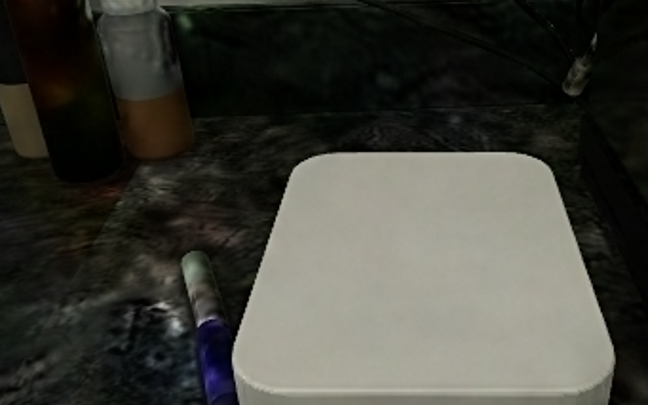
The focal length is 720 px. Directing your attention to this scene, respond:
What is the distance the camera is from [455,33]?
609 mm

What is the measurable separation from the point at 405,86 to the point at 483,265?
1.702ft

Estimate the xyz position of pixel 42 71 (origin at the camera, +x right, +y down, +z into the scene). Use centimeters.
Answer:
(-20.1, -9.5, 54.7)

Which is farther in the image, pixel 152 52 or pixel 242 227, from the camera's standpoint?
pixel 152 52

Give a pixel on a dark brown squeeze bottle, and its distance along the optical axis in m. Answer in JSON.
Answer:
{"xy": [56, 0], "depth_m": 0.524}

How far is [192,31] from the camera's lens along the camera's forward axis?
2.105 ft

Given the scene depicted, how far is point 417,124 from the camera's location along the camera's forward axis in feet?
2.11

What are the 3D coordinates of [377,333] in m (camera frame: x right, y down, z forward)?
(0.010, 0.024, 0.135)

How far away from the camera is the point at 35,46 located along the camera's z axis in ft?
1.76

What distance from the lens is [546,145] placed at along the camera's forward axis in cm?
58.9

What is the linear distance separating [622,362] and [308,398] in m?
0.30

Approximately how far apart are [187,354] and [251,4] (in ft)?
1.11

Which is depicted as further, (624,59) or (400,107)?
(400,107)

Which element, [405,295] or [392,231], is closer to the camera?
[405,295]

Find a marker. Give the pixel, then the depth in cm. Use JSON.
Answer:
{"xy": [213, 305], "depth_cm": 42.2}

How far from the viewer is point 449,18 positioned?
61.8 centimetres

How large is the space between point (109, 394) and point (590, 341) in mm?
320

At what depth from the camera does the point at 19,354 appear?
16.94 inches

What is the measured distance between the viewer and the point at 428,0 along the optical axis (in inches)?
24.20
